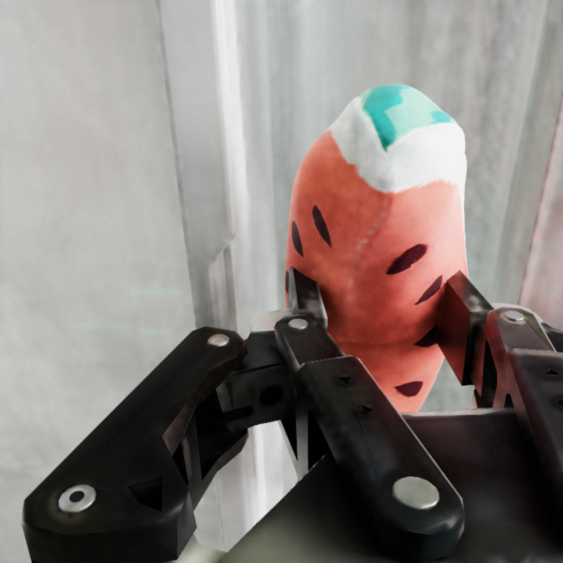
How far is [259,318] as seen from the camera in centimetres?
14.1

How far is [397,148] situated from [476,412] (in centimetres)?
5.3

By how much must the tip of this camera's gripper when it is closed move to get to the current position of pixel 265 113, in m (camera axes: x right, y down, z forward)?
(-0.034, -0.071, 0.052)

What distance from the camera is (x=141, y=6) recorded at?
0.776ft

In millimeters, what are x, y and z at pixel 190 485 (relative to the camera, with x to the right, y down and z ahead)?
(-18, 40, 108)

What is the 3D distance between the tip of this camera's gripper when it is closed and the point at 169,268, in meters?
0.15

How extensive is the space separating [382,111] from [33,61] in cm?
20.4

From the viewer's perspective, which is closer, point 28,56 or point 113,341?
point 28,56

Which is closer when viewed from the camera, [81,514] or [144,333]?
[81,514]

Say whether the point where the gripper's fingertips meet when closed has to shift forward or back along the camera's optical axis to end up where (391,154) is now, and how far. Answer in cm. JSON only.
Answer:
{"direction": "back", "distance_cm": 6.2}

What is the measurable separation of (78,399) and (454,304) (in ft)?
0.92

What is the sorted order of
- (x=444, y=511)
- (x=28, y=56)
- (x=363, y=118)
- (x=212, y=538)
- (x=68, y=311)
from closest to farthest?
(x=444, y=511) < (x=363, y=118) < (x=28, y=56) < (x=68, y=311) < (x=212, y=538)

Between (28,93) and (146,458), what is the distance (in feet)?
0.76

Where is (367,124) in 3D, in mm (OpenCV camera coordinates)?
(18, -32, 114)

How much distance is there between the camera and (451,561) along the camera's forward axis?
0.07 meters

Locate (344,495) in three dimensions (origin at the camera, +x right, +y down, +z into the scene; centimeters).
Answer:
(1.0, 3.2, 8.4)

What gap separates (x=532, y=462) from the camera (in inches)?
3.41

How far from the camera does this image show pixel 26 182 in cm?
28.4

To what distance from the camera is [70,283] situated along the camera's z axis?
31.2cm

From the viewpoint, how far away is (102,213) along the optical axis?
0.29 metres

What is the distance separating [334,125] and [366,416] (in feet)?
0.24

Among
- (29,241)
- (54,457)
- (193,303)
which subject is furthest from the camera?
(54,457)

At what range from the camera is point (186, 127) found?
143 millimetres

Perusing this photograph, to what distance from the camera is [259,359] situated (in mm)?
125

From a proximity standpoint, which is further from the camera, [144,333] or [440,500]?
[144,333]

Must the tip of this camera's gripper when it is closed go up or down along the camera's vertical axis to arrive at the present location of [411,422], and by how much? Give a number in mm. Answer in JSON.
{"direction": "down", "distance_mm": 23}

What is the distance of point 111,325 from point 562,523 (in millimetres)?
284
